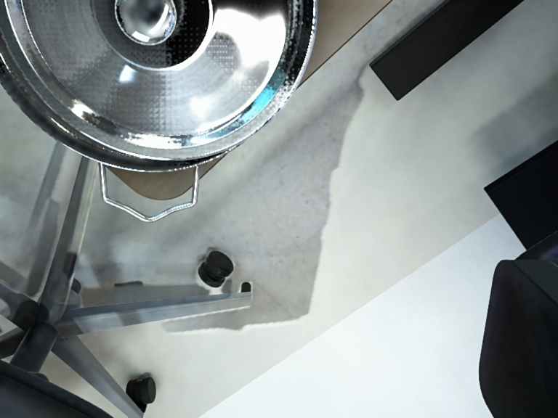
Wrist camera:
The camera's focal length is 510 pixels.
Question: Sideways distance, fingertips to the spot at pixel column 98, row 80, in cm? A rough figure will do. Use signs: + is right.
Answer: -4

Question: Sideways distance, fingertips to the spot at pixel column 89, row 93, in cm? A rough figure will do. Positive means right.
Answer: -5

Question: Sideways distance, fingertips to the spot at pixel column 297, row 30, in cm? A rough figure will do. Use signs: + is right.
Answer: 2

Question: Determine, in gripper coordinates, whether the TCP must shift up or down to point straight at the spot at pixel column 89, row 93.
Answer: up

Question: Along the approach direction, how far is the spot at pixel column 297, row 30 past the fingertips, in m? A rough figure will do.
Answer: 0.08

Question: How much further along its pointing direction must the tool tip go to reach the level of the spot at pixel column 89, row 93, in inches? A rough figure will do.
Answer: 4

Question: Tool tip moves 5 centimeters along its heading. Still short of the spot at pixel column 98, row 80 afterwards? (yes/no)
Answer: Yes

